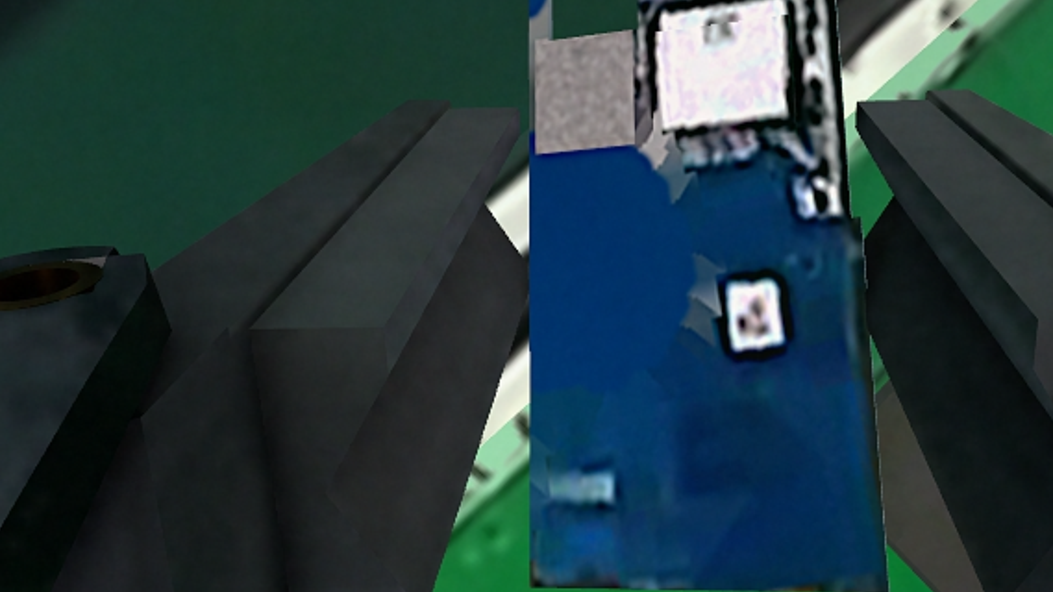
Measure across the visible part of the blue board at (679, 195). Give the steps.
Actual span ≈ 3.6 cm
Edge pixels: (529, 195), (849, 195)
Apparent span = 849 - 529 = 320 px
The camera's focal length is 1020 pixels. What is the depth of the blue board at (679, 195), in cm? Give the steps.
Distance from the camera = focal length · actual span / apparent span = 1020 · 3.6 / 320 = 11.5 cm
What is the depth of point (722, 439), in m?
0.106
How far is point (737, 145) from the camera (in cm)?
11.2
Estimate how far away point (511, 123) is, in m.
0.104
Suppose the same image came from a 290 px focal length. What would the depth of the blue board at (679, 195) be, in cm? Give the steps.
Distance from the camera = focal length · actual span / apparent span = 290 · 3.6 / 320 = 3.3 cm
